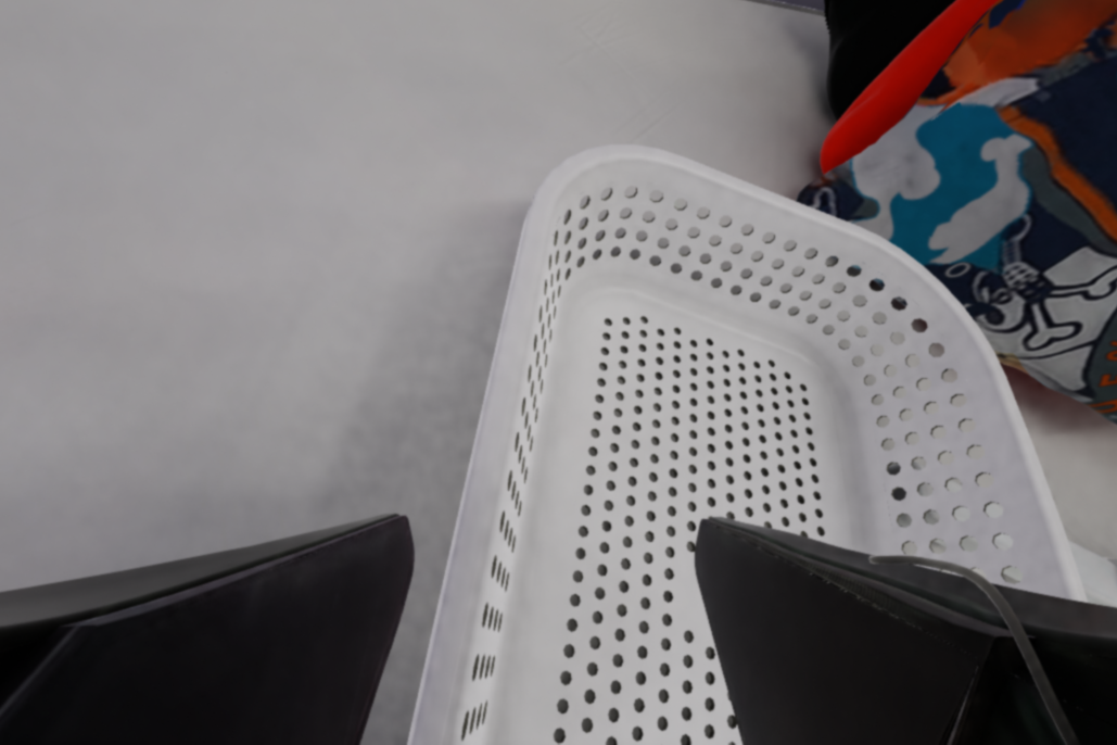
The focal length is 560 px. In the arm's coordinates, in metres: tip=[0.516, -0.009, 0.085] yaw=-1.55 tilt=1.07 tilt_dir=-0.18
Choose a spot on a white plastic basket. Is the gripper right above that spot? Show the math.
White plastic basket: pixel (538, 415)
Going straight down, the gripper lands at: (478, 562)
Offset right in the picture ≈ 0.035 m
Offset up in the picture ≈ 0.072 m
Picture right, in the arm's axes = (cos(yaw), sin(yaw)) = (cos(-1.55), sin(-1.55)) = (0.021, -1.000)
Picture up, in the arm's axes = (-sin(yaw), cos(yaw)) = (1.000, 0.021)
Move = offset right · picture right + offset up · picture up = 0.035 · (0.021, -1.000) + 0.072 · (1.000, 0.021) = (0.073, -0.033) m
Target = tip + move = (0.516, -0.009) + (0.073, -0.033) = (0.589, -0.042) m
Length of the move = √(0.073² + (-0.033)²) = 0.080 m
Lined up (within 0.02 m)? 0.080 ≥ 0.02, so no
